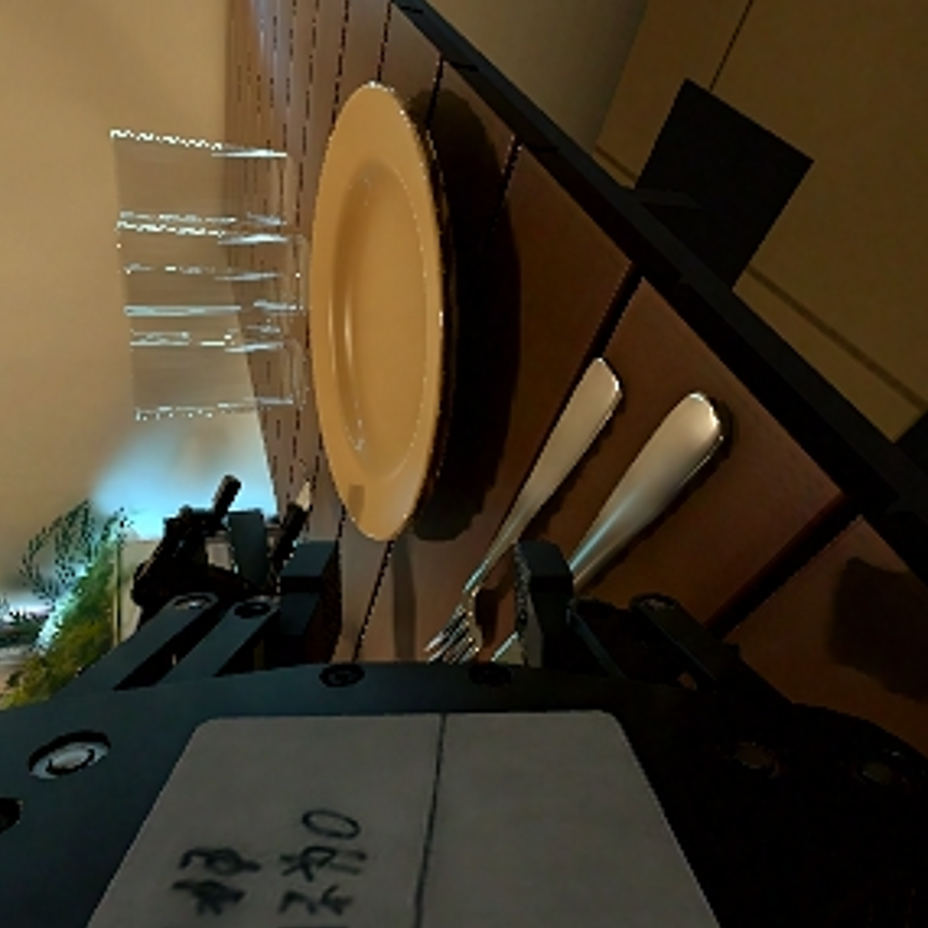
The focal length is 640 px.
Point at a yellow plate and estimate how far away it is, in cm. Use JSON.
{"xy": [369, 288], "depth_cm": 37.3}
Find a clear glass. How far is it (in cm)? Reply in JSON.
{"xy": [151, 271], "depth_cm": 49.3}
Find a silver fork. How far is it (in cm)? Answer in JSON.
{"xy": [584, 415], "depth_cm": 19.9}
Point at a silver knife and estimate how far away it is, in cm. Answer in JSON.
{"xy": [633, 512], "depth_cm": 18.0}
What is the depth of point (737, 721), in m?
0.061
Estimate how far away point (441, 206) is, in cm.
24.0
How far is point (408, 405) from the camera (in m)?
0.328
